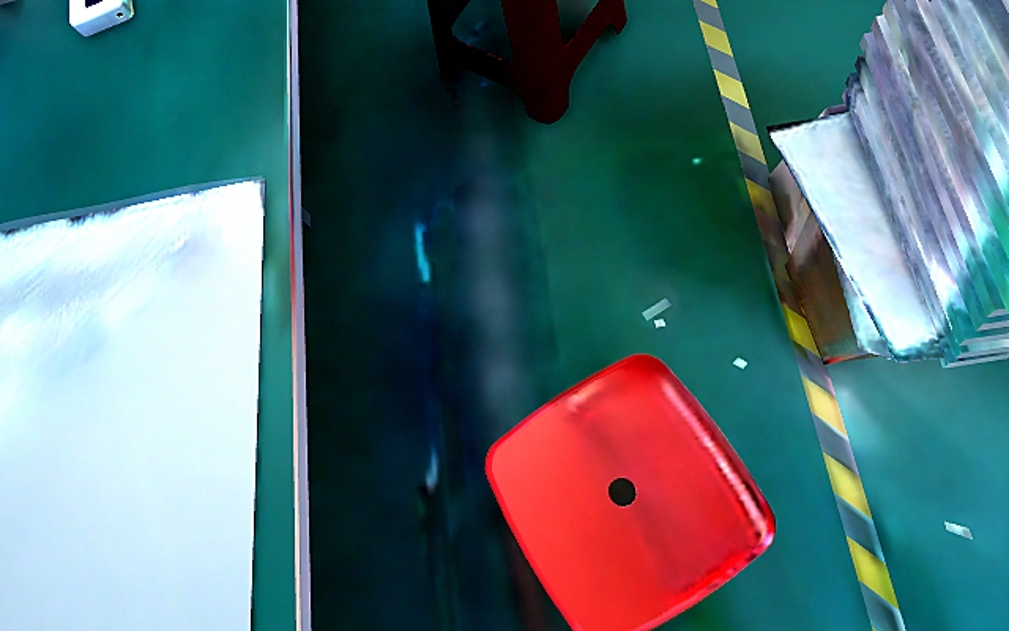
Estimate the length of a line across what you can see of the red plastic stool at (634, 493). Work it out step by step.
True size ≈ 29.5 cm
Opposite edges: (529, 564), (723, 435)
Size in the image = √((723 − 529)² + (564 − 435)²) = 233 px
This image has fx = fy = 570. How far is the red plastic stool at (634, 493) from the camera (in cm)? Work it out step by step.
Distance from the camera = focal length × true size ÷ size in the image = 570 × 29.5 ÷ 233 = 72.2 cm
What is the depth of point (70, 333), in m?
0.553
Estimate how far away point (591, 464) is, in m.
0.741
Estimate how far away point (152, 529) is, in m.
0.480
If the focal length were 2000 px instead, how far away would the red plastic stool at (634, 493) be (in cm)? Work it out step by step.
Distance from the camera = focal length × true size ÷ size in the image = 2000 × 29.5 ÷ 233 = 253.2 cm
